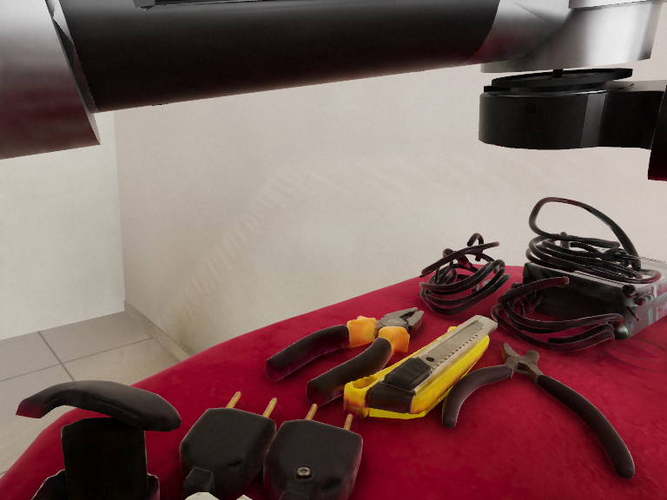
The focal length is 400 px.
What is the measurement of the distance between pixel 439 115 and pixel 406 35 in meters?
0.711

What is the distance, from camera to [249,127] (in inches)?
46.22

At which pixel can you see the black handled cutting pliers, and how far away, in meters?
[525,366], 0.256 meters

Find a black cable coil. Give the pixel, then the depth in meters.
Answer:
[449, 285], 0.329 meters

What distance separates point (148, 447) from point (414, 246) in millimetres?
700

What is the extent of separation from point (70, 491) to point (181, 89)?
13.5 cm

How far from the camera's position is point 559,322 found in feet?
0.912

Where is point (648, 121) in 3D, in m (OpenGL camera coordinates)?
(0.092, 0.038, -0.116)

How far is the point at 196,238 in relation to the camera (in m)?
1.497

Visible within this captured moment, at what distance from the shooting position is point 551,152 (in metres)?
0.624

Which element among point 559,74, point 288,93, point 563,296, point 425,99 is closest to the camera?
point 559,74

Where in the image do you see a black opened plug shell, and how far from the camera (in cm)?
(100,465), 13.4 cm

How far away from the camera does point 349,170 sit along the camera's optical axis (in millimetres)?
923

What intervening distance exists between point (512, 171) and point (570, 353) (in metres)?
0.449

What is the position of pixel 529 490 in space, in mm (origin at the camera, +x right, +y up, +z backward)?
(82, -101, -167)

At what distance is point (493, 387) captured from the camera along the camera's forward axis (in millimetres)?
242

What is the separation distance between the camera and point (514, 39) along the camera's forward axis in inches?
4.32

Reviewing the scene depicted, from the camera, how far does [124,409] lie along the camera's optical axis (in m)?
0.129

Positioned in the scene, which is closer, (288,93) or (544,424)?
(544,424)

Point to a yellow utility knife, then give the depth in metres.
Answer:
[430,387], 0.207 metres

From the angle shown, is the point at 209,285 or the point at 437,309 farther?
the point at 209,285
